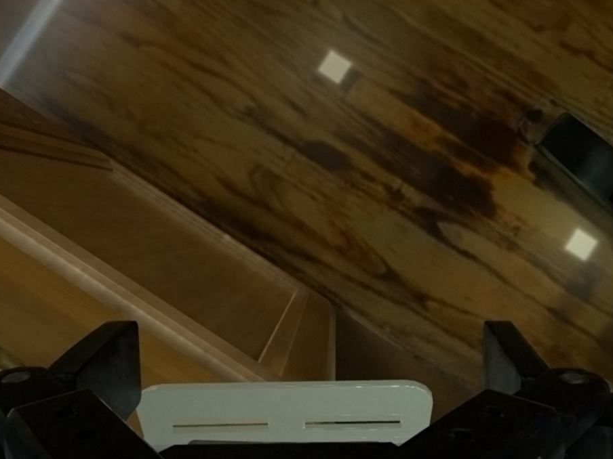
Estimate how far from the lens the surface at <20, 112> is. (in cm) 93.6 centimetres
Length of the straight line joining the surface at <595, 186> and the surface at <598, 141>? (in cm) 7.2 centimetres
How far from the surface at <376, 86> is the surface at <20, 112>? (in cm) 55.7 centimetres
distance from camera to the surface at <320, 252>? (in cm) 109.2 centimetres
